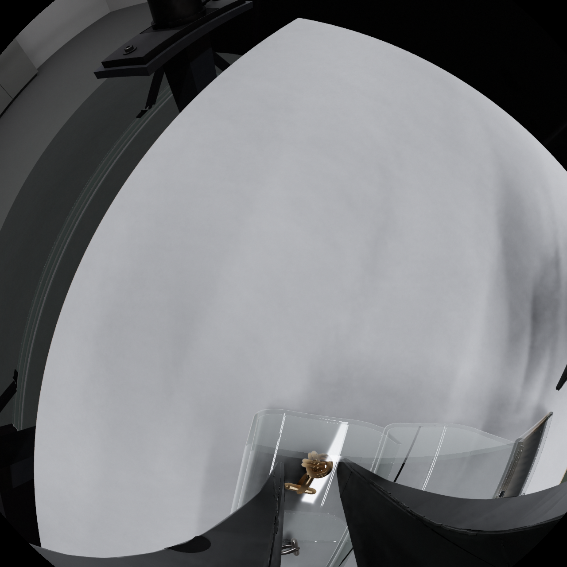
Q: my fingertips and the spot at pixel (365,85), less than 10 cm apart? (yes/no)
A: no
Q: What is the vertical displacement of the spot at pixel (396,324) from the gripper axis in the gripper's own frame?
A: up by 4.1 cm
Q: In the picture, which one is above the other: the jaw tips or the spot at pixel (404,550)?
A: the jaw tips
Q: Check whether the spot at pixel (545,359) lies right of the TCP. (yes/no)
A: yes
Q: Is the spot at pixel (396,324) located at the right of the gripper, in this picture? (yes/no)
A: yes
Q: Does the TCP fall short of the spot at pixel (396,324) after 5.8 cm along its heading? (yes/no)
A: no
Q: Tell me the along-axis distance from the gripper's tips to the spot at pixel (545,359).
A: 3.1 cm
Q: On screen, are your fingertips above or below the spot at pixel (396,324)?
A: below
